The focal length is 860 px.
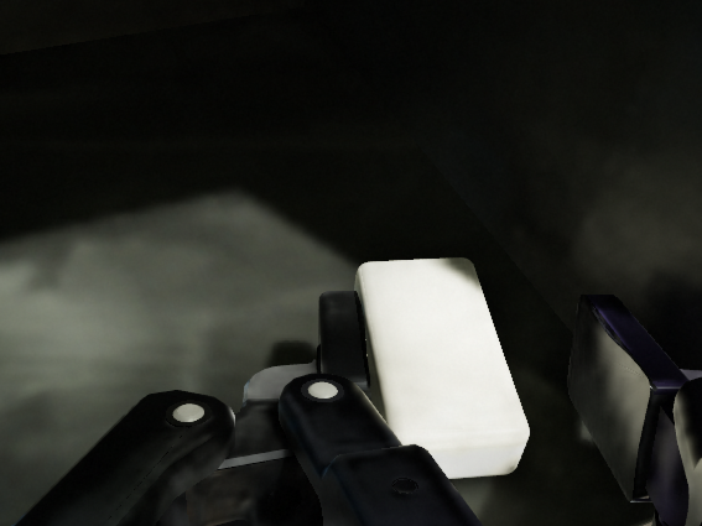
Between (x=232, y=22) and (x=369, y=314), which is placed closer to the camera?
(x=369, y=314)

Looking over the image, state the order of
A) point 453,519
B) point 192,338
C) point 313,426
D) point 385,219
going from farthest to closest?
point 385,219
point 192,338
point 313,426
point 453,519

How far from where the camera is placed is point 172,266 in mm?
198

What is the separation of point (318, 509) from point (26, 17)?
0.636ft

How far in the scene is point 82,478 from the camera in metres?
0.099

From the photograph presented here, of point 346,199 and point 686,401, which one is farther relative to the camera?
point 346,199

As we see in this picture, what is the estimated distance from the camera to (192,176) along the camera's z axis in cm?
22.2

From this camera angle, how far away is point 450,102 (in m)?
0.216

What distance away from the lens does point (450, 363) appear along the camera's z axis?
0.163 metres

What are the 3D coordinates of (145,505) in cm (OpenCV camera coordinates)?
(-2.3, 2.7, 9.7)

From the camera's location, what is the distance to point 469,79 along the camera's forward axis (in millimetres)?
205

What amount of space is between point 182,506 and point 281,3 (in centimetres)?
21.1

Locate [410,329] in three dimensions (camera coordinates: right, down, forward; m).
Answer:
(0.012, 0.013, 0.169)

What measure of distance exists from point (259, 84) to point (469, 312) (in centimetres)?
11.5

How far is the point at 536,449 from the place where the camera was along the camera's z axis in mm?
169

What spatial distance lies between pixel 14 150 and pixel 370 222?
9.6 centimetres

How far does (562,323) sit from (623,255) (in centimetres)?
2.9

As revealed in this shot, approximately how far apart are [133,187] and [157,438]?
0.121 m

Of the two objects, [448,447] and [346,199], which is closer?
[448,447]

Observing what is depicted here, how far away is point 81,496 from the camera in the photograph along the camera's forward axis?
0.314 ft

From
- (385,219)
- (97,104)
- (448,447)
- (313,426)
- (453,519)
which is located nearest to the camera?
(453,519)

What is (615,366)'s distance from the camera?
145 mm

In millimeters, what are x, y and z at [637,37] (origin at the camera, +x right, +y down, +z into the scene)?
(50, -39, 151)
